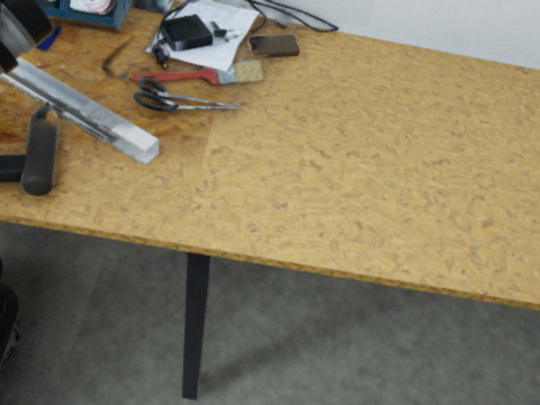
Operator: The red handled paint brush at (244, 73) — depth? Use inches. Digits only.
Robot: 42.1
Operator: Next, the distance between the red handled paint brush at (244, 73) and the blue parts bin at (77, 15). Use inches. Digits only.
Robot: 13.5
Operator: Give the range difference of the black charger at (195, 34) relative to the metal offcut at (144, 142). Use inches. Digits only.
Robot: 7.5
Operator: Compare the depth of the brown rectangular block at (278, 46) and point (359, 204); which is closer to the camera?
Robot: point (359, 204)
Operator: Compare the depth of point (538, 93) and the black handled scissors at (136, 99); which is closer to the camera?
Robot: black handled scissors at (136, 99)
Operator: If you measured straight from the metal offcut at (144, 142) to the black charger at (195, 34) with a ruler, what would you get? Use inches. Digits only.
Robot: 12.0
